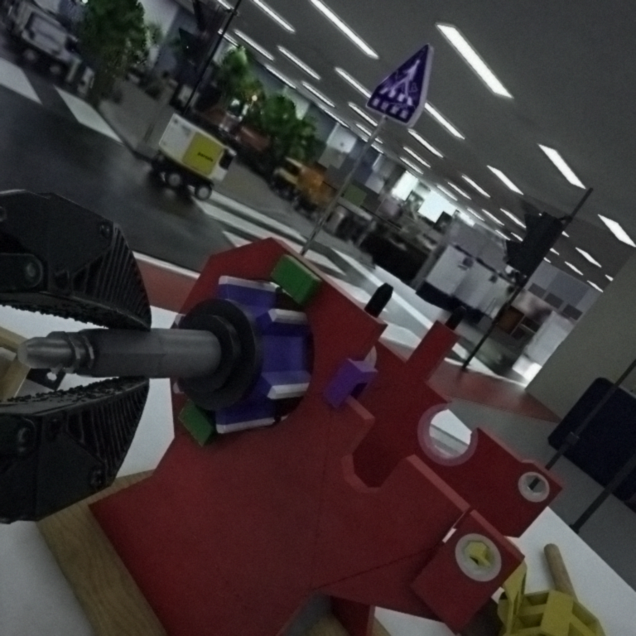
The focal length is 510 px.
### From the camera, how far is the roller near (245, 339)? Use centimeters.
21.9 cm

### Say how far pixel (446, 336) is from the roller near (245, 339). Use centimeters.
14.5 cm

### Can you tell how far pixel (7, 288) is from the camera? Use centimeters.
10.8 cm

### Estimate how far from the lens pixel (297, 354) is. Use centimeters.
24.7 cm

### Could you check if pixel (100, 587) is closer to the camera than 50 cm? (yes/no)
yes

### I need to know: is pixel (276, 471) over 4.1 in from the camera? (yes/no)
yes

